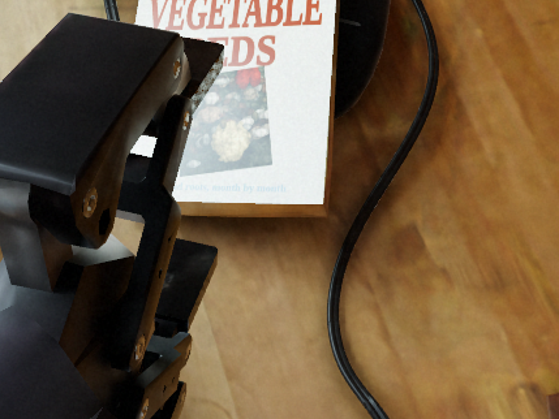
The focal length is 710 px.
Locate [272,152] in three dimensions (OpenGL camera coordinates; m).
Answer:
(-0.003, 0.026, -0.329)

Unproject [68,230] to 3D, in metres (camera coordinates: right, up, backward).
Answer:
(-0.038, -0.004, -0.127)

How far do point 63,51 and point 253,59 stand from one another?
208 mm

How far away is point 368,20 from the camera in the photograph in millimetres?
376

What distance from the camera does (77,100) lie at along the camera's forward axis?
0.445ft

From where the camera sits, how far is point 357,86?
0.37 meters

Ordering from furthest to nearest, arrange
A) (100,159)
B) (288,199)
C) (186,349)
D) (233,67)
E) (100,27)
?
(233,67) → (288,199) → (186,349) → (100,27) → (100,159)

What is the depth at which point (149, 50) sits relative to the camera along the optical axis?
0.15m

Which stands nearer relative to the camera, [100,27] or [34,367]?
[34,367]

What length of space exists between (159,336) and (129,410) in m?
0.05

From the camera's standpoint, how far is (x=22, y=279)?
140 millimetres

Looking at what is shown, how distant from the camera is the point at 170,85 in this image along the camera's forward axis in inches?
6.26

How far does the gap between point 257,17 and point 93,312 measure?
0.790ft

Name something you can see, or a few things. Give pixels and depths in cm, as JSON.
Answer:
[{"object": "black power cable", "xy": [334, 289], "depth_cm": 35.0}]

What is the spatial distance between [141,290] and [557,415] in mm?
259

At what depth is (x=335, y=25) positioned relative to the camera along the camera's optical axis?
355 mm

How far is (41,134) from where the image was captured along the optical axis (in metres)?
0.13

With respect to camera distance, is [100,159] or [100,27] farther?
[100,27]
